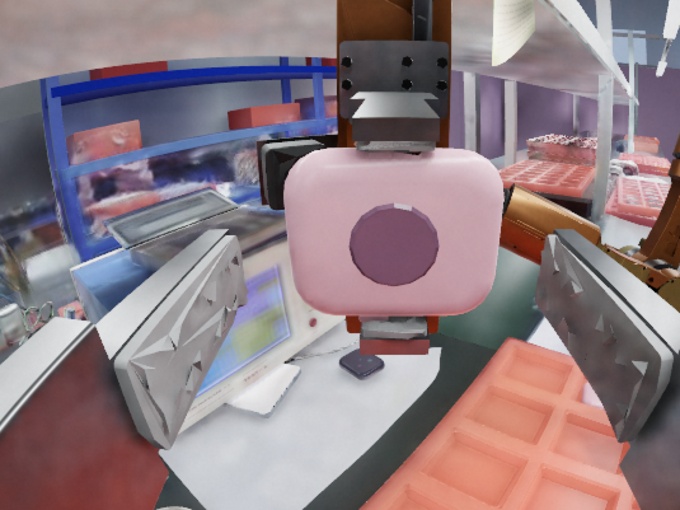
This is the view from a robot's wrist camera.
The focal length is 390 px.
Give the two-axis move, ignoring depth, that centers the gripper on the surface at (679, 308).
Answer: right by 296 millimetres, down by 149 millimetres
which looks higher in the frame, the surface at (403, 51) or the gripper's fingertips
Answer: the surface at (403, 51)
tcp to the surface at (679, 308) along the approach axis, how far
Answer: 198 millimetres
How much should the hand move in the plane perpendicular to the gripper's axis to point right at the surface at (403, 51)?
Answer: right by 5 millimetres, up by 46 millimetres
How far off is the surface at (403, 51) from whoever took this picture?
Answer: 121 millimetres
